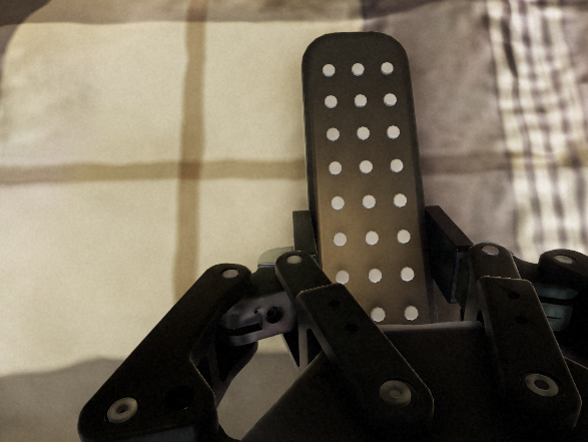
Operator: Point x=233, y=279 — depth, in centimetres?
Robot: 11.4 cm.
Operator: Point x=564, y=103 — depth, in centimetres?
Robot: 18.8 cm.
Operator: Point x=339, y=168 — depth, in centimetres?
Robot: 16.1 cm.
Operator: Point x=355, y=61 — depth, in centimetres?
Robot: 17.2 cm.
